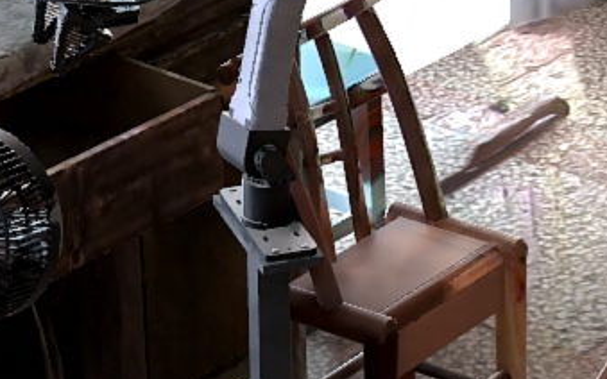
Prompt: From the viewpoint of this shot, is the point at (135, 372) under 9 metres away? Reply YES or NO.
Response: YES.

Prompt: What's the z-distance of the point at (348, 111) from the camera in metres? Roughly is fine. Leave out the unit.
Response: 5.1

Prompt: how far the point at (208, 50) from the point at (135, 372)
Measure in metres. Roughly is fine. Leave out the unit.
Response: 0.5

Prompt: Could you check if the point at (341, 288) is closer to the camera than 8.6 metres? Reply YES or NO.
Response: YES.

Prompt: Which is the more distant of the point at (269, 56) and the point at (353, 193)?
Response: point at (353, 193)

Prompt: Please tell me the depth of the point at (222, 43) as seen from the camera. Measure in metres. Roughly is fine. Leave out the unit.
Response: 4.9

